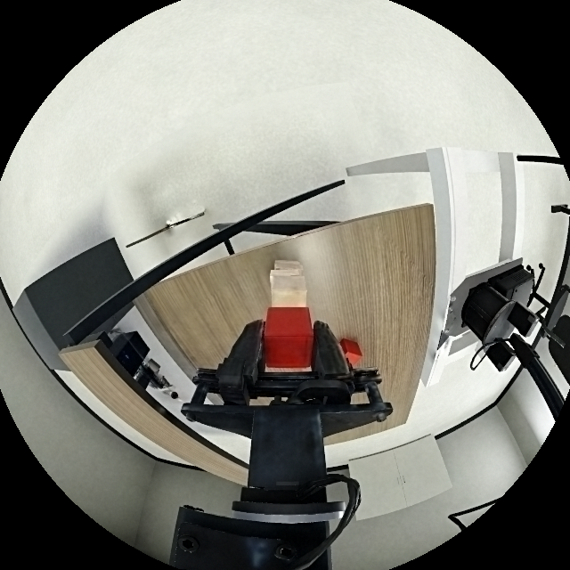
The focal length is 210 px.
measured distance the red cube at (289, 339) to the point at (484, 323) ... 33 cm
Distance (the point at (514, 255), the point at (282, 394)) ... 49 cm
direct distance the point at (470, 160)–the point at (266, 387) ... 42 cm
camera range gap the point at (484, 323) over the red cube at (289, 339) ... 10 cm
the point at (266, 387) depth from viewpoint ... 10 cm
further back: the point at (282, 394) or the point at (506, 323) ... the point at (506, 323)
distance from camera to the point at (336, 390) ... 8 cm
